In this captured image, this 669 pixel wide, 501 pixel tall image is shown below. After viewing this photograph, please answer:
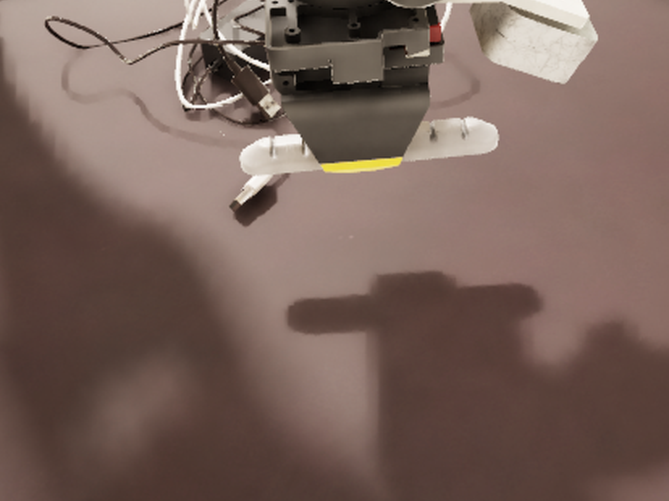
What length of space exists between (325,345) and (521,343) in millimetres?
96

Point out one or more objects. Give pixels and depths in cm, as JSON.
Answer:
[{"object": "black cable", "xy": [259, 91], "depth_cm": 51.0}]

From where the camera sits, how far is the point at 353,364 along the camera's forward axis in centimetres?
39.1

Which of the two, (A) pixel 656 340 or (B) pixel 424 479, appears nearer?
(B) pixel 424 479

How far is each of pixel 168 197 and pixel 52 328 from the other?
10.3cm

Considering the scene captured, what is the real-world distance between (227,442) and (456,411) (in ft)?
0.34

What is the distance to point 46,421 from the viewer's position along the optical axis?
381 millimetres

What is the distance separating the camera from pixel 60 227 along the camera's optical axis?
465 mm

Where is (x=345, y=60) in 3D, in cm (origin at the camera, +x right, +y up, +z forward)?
(0.4, 6.9, 29.1)

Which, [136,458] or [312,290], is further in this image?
[312,290]

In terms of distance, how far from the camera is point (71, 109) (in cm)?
53.6

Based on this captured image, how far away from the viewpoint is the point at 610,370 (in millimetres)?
380

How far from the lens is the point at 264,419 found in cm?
37.5

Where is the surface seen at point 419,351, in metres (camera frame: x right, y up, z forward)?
(0.041, -0.049, 0.394)

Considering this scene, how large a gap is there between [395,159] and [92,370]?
0.594 ft

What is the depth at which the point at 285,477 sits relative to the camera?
0.35 meters

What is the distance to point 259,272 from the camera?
17.06 inches

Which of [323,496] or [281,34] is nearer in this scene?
[281,34]
